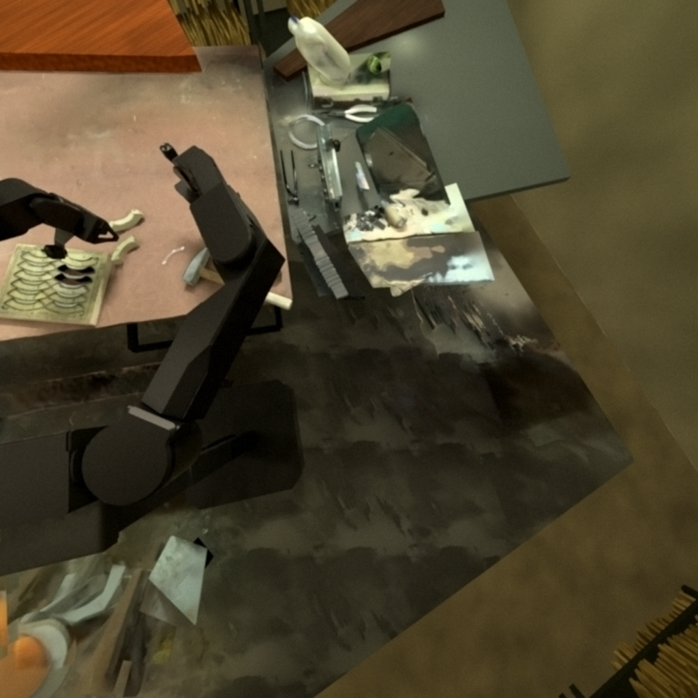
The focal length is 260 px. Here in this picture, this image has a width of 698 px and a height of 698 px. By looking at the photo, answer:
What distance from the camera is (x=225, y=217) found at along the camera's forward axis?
0.423 m

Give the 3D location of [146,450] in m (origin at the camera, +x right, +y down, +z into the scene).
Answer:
(-0.295, 0.149, 0.372)

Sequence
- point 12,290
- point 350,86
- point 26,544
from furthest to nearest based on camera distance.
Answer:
point 350,86
point 12,290
point 26,544

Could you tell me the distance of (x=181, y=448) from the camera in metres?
0.406

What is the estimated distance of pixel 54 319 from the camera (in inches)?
26.66

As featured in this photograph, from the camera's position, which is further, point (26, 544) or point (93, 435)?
point (26, 544)

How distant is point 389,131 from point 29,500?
50.84 inches

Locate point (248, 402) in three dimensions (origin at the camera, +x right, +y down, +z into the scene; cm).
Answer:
(-57.3, 30.5, 145.4)

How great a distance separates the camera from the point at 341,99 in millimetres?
913

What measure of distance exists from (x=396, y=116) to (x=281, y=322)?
106.9cm

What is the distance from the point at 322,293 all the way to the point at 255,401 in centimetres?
92.0

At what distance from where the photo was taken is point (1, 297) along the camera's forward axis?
26.59 inches

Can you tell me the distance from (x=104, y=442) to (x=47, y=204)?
1.732 feet

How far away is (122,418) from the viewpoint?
37.2 cm

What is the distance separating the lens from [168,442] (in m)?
0.378

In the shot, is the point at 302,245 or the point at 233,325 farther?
the point at 302,245

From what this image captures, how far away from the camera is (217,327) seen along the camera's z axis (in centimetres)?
40.0
